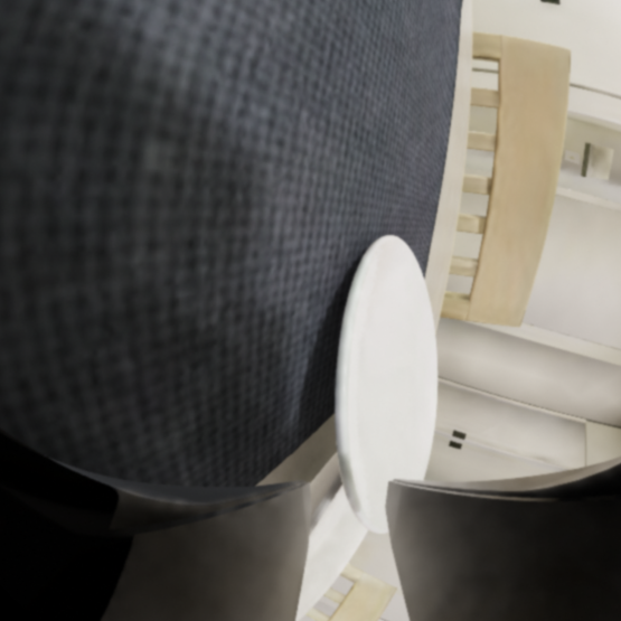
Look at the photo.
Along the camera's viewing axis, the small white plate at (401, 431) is fifteen centimetres out.
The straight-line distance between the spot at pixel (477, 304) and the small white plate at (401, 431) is thirty-six centimetres.
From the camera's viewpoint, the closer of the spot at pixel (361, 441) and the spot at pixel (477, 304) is the spot at pixel (361, 441).
